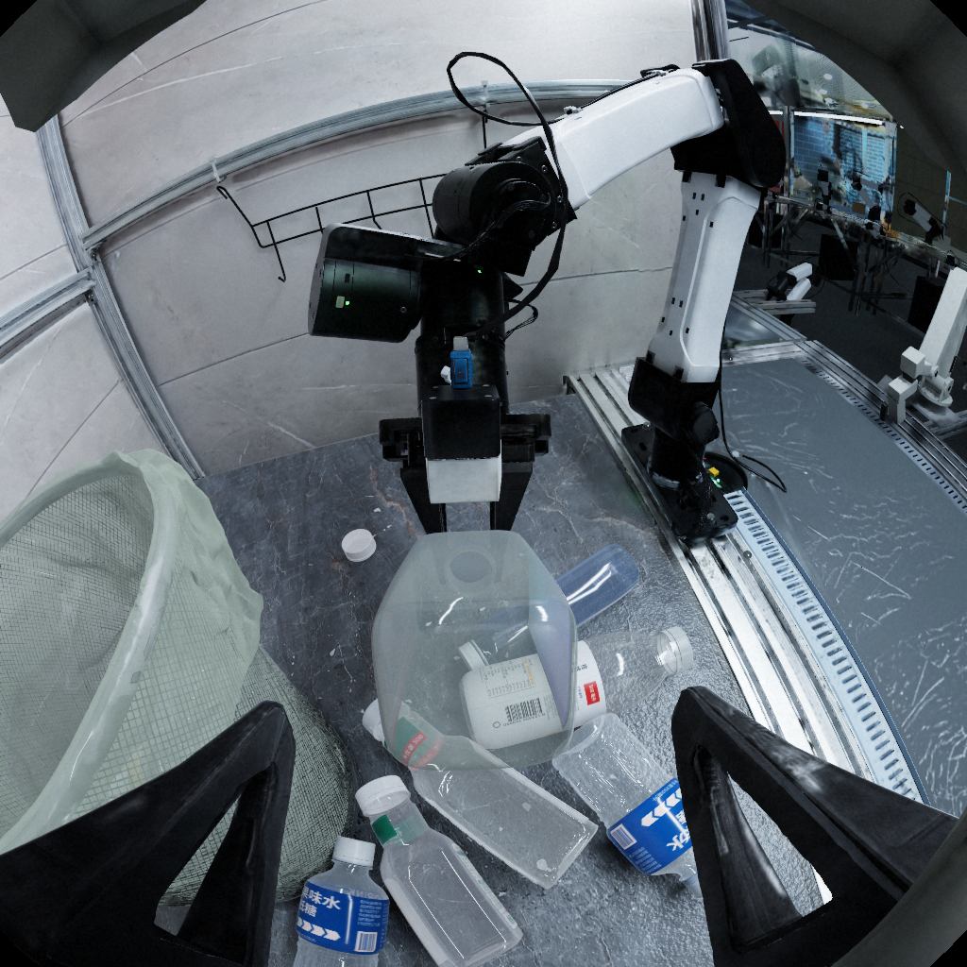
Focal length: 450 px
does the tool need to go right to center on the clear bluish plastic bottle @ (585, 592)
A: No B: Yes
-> B
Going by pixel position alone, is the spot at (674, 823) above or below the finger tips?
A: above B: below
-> B
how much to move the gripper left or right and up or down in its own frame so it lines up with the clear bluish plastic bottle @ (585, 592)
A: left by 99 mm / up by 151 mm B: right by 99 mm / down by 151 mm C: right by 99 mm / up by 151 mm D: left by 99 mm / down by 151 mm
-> B
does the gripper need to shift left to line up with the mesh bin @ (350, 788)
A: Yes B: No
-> A
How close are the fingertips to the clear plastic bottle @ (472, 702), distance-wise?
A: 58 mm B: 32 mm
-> B
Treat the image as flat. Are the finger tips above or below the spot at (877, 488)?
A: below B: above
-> A
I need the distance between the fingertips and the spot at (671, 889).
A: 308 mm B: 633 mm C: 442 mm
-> A
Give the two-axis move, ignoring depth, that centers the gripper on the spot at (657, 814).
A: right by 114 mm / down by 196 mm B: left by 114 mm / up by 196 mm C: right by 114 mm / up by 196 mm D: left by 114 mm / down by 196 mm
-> A
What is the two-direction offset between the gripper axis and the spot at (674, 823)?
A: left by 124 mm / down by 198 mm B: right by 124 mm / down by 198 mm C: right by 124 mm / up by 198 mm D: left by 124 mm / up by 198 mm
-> B
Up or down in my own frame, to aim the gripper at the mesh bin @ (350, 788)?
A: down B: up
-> A
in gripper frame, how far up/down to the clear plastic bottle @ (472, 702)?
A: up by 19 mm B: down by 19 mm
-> B
